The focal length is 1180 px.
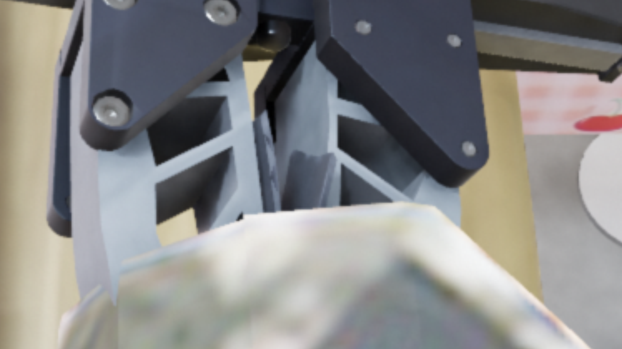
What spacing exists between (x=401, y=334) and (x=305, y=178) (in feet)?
0.145

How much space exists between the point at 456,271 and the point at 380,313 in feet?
0.037

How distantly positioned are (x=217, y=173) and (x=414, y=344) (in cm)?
5.0

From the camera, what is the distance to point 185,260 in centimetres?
15.2

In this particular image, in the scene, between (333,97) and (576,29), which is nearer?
(333,97)

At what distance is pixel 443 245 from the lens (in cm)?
14.8

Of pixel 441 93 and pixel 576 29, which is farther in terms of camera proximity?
pixel 576 29

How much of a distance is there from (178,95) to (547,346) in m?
0.063

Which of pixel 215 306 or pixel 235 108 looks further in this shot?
pixel 235 108

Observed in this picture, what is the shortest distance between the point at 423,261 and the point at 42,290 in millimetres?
489

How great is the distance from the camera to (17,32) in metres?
0.677

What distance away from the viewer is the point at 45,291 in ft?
1.995

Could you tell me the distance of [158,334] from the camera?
0.488 feet

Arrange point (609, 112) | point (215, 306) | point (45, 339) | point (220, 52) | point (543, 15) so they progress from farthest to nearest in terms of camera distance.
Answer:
point (609, 112) → point (45, 339) → point (543, 15) → point (220, 52) → point (215, 306)

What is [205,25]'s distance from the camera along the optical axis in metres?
0.171

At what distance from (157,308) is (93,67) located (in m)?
0.035

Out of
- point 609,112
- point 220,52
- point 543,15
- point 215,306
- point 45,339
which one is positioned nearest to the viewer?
point 215,306

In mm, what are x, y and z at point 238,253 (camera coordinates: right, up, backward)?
(-9, -10, -148)

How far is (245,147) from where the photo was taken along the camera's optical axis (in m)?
0.172

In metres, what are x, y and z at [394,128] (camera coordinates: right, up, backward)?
(0.013, 0.007, -0.180)

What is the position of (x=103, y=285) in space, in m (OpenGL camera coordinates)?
(-0.028, -0.015, -0.161)

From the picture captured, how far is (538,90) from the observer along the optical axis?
3.590 ft

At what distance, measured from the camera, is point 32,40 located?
2.214 ft
